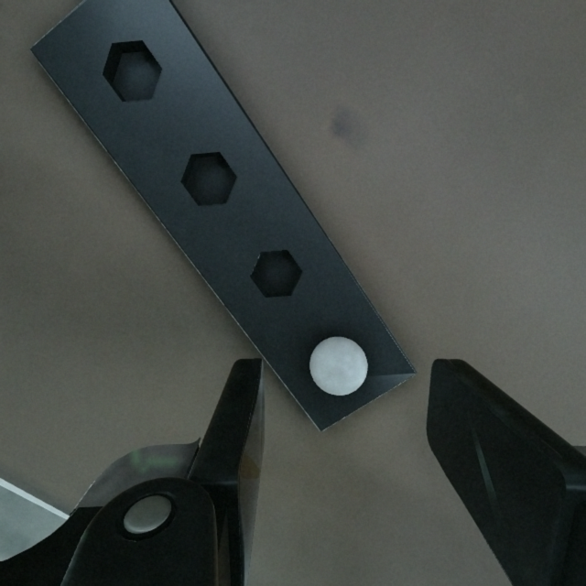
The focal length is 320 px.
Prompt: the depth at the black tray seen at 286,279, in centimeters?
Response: Approximately 12 cm.

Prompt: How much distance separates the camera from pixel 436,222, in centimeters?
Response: Around 12 cm.

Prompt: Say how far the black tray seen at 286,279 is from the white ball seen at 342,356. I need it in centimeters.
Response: Just about 3 cm.

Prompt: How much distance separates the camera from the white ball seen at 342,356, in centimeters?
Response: Depth: 10 cm.

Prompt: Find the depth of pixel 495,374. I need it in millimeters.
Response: Around 131 mm.

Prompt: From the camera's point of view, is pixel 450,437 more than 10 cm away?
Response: No

